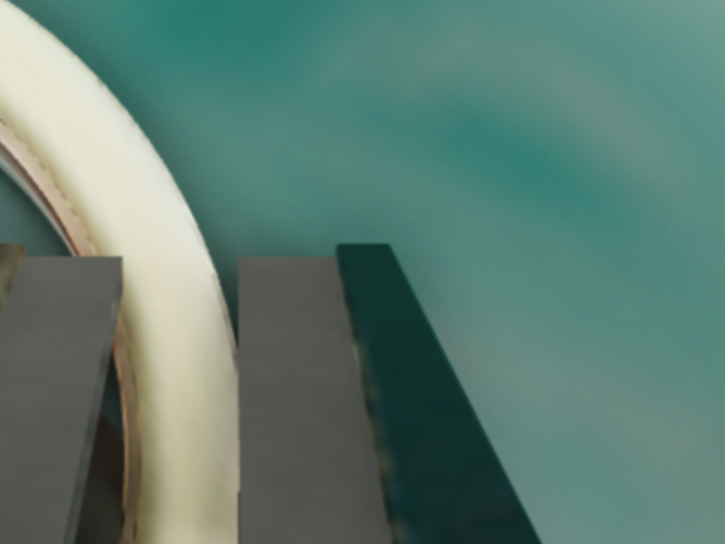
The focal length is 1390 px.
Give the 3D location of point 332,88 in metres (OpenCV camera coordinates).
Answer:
(-0.003, -0.017, 0.130)

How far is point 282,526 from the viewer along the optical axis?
0.070 metres

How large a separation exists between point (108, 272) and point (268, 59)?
36mm

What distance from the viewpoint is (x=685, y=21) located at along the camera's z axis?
0.442 ft

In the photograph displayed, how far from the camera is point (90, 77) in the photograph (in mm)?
112

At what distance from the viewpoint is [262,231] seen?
0.126 metres

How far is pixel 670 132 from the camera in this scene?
13.2 cm

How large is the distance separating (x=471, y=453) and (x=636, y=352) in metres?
0.053

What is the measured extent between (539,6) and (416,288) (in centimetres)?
3.0

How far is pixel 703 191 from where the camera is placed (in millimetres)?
131

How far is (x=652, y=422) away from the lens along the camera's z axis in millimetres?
125

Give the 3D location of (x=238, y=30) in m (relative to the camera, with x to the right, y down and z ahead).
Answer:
(-0.012, -0.023, 0.131)

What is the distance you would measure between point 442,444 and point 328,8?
0.213ft

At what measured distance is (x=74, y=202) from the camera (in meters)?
0.109

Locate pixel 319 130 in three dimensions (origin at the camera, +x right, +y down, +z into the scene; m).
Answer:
(-0.004, -0.013, 0.129)

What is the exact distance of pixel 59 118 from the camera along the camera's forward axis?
11.1 centimetres
